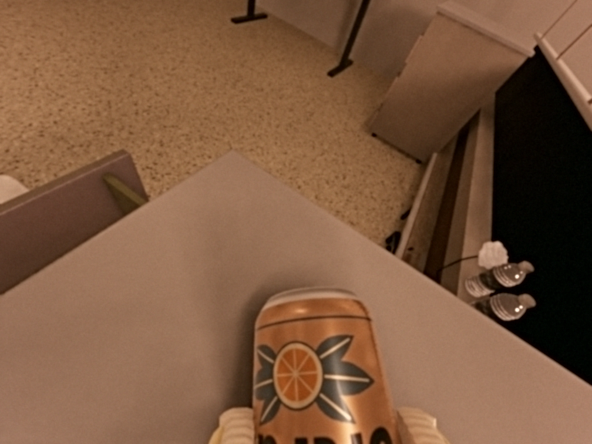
Operator: Who's farther from the camera here, the spot at (417, 47) or the water bottle near (492, 278)? Use a full sentence.
Robot: Comparing the water bottle near (492, 278) and the spot at (417, 47), the more distant object is the spot at (417, 47).
Operator: Can you tell how far the spot at (533, 394) is from the camera (cm)? Use a full sentence.
Robot: The spot at (533, 394) sits 17.6 cm from the camera.
Operator: Depth to the spot at (256, 335), please. Report lengths in cm. Use a full sentence.
Robot: The estimated depth of the spot at (256, 335) from the camera is 11.7 cm.
Operator: How far away from the viewer does the spot at (578, 148) sit (cm)? Use a full sentence.
Robot: The estimated depth of the spot at (578, 148) from the camera is 81.2 cm.
